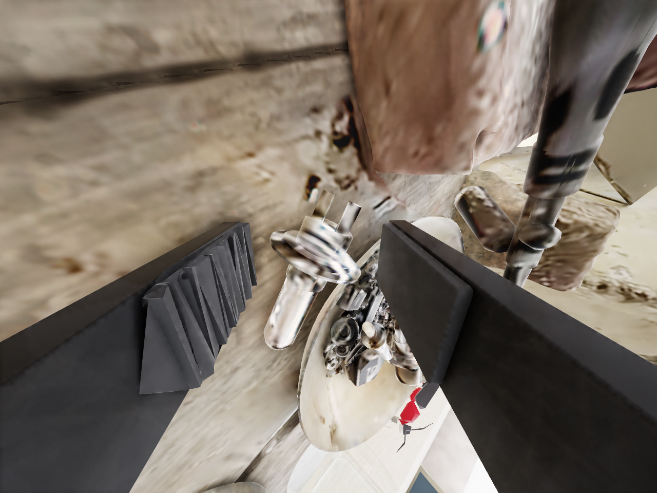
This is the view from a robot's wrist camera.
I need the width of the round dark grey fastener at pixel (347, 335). Measured across, the round dark grey fastener at pixel (347, 335) comes to 1.9 centimetres.
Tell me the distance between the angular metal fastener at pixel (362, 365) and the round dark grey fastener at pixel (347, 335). As the crow flies, the angular metal fastener at pixel (362, 365) to the round dark grey fastener at pixel (347, 335) is 3.8 centimetres.
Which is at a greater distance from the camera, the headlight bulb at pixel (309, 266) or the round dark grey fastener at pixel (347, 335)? As for the headlight bulb at pixel (309, 266) and the round dark grey fastener at pixel (347, 335), the farther away is the round dark grey fastener.
